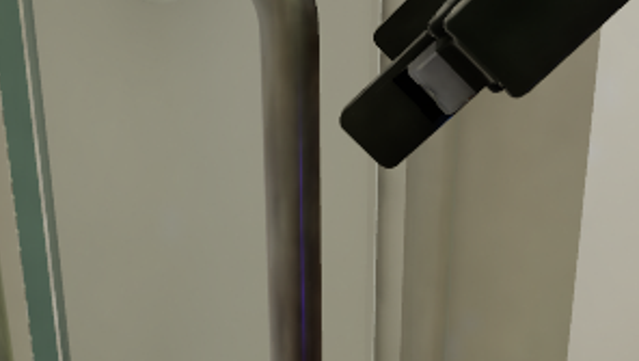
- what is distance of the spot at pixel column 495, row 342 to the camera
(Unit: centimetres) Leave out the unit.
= 109.0
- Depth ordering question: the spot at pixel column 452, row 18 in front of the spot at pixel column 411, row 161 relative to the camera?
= Yes.
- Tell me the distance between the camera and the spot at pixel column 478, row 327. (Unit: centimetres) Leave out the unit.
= 109.8
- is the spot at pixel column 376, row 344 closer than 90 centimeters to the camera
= No.
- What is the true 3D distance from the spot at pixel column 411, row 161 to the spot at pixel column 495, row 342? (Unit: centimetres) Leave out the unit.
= 19.6
